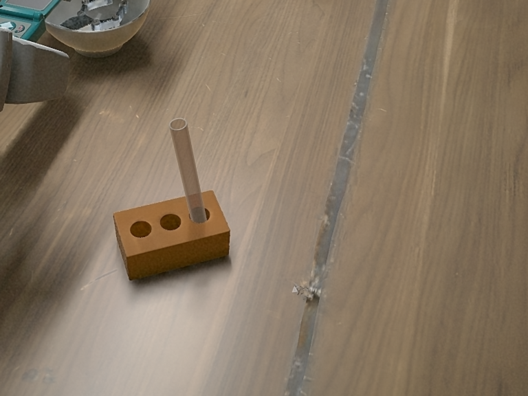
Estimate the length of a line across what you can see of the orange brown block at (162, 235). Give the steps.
Physical size ≈ 10.2 cm
Opposite edges: (119, 247), (225, 219)
Size in the image = sqrt((225 - 119)^2 + (247 - 219)^2) = 110 px
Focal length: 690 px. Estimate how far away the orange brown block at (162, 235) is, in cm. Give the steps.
Depth = focal length * physical size / size in the image = 690 * 10.2 / 110 = 64.0 cm
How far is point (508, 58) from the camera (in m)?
0.916
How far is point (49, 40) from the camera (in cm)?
87.1
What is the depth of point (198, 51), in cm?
87.7
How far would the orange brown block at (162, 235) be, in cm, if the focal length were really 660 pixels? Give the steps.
Depth = focal length * physical size / size in the image = 660 * 10.2 / 110 = 61.2 cm
